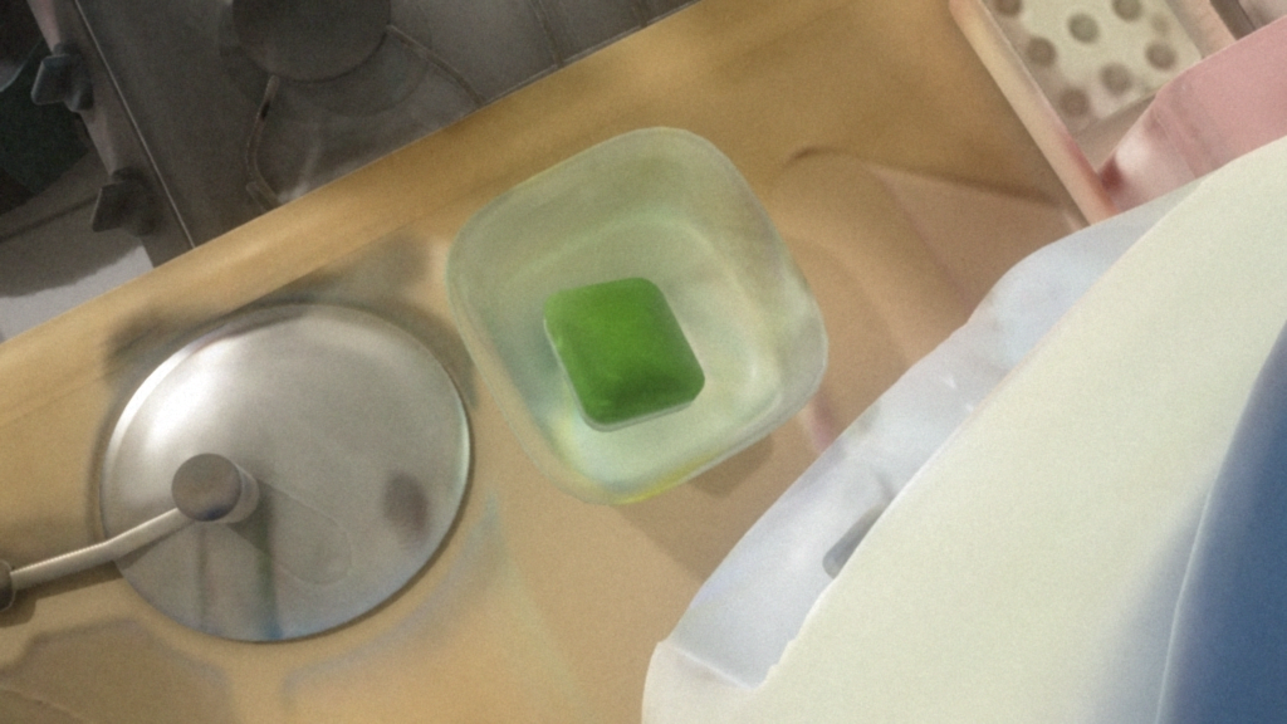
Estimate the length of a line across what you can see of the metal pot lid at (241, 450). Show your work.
Actual span: about 15.2 cm
Edges: (219, 637), (258, 311)
Apparent span = sqrt((258 - 219)^2 + (637 - 311)^2) = 328 px
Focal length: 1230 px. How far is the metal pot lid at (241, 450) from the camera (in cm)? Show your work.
Distance from the camera = focal length * actual span / apparent span = 1230 * 15.2 / 328 = 57.0 cm
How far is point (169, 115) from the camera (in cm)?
67.8
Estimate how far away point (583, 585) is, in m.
0.58
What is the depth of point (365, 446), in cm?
57.4
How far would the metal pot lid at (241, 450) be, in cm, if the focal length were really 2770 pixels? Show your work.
Distance from the camera = focal length * actual span / apparent span = 2770 * 15.2 / 328 = 128.4 cm
